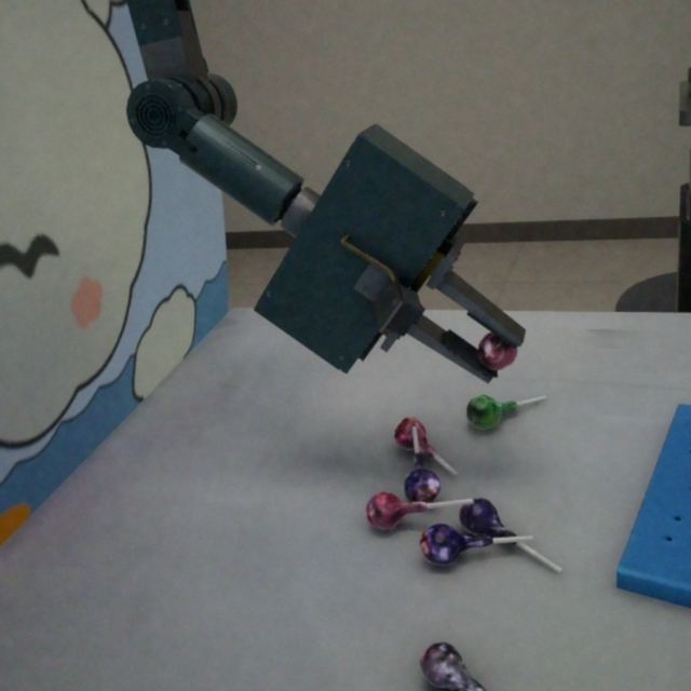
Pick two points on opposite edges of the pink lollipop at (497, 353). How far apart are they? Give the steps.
Actual size: about 2.6 cm
Endpoints: (479, 343), (512, 363)
Size in pixels = sqrt((512 - 479)^2 + (363 - 343)^2) = 39 px
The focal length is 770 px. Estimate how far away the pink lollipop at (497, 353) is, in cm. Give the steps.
Distance from the camera = focal length * actual size / size in pixels = 770 * 2.6 / 39 = 51.3 cm
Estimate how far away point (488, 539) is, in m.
0.518
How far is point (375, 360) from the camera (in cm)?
79.8
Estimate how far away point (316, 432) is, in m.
0.695
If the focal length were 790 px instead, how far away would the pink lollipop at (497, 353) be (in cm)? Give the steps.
Distance from the camera = focal length * actual size / size in pixels = 790 * 2.6 / 39 = 52.7 cm
